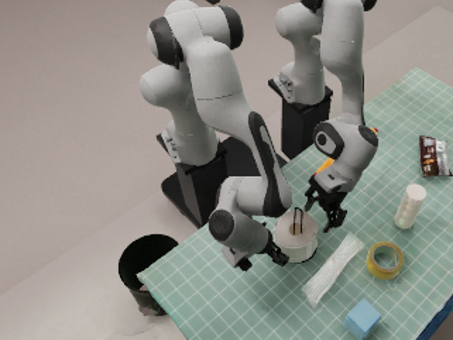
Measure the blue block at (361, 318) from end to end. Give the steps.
Real span ≈ 8.9 cm
Edge pixels: (351, 331), (372, 307)
Apparent span = √((372 - 351)² + (331 - 307)²) = 32 px
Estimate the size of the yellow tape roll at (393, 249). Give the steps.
Real span ≈ 11.0 cm
Edge pixels: (376, 276), (392, 244)
Apparent span = √((392 - 376)² + (276 - 244)²) = 36 px
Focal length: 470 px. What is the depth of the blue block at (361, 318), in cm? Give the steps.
Distance = focal length × real span / apparent span = 470 × 8.9 / 32 = 130.7 cm
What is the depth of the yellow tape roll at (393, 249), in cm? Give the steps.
Distance = focal length × real span / apparent span = 470 × 11.0 / 36 = 143.6 cm
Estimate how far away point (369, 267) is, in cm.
139.8
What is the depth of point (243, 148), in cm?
240.0
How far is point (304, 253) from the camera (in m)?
1.375
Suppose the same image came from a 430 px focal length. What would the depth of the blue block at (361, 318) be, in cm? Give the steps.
Distance = focal length × real span / apparent span = 430 × 8.9 / 32 = 119.6 cm
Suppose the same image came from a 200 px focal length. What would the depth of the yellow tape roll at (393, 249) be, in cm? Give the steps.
Distance = focal length × real span / apparent span = 200 × 11.0 / 36 = 61.1 cm
